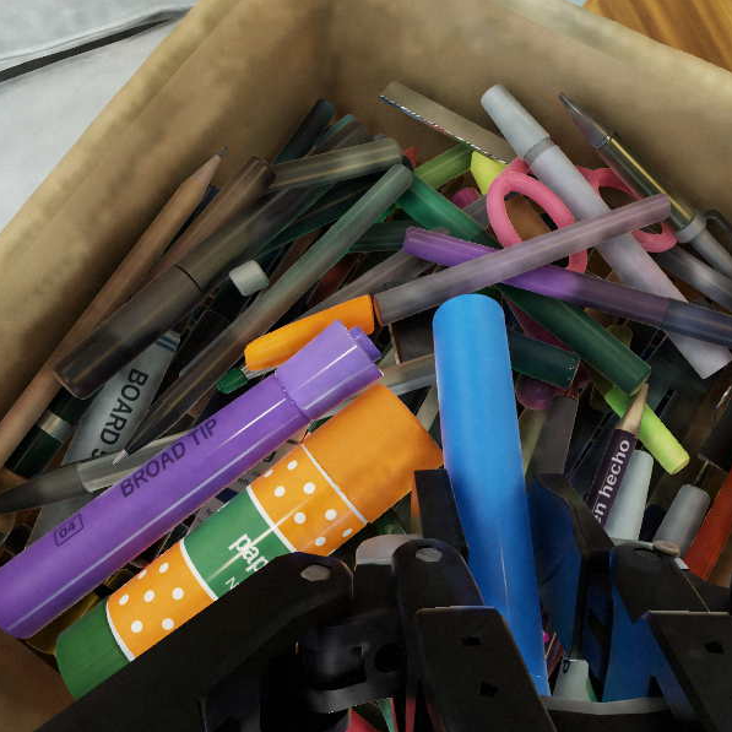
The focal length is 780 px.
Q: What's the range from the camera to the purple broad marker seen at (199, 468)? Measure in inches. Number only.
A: 7.5
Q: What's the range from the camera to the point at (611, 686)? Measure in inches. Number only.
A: 4.6
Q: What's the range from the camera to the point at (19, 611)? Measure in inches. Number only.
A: 7.5
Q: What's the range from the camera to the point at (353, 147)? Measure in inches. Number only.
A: 9.7
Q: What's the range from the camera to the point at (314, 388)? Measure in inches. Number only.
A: 7.5
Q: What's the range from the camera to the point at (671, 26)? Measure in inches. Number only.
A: 13.5
